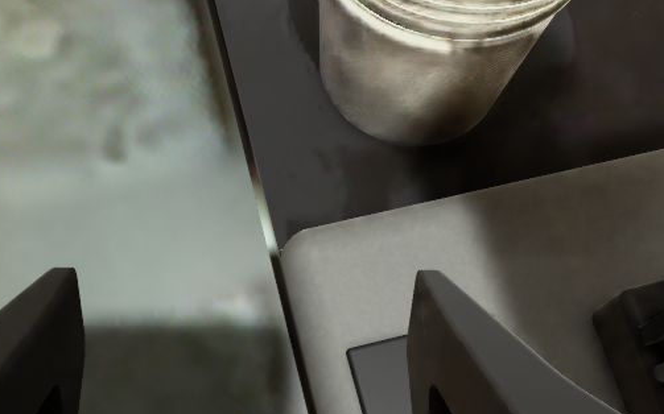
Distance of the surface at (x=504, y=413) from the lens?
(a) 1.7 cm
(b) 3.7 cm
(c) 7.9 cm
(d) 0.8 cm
(c)

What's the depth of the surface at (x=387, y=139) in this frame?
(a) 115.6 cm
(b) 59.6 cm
(a)

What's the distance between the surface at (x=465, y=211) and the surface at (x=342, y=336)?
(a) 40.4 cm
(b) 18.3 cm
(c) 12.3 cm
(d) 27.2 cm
(b)

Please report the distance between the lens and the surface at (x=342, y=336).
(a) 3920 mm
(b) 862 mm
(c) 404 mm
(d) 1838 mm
(b)

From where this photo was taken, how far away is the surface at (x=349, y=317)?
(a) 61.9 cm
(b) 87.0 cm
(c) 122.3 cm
(b)

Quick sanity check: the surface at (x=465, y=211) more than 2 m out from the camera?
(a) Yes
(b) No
(b)

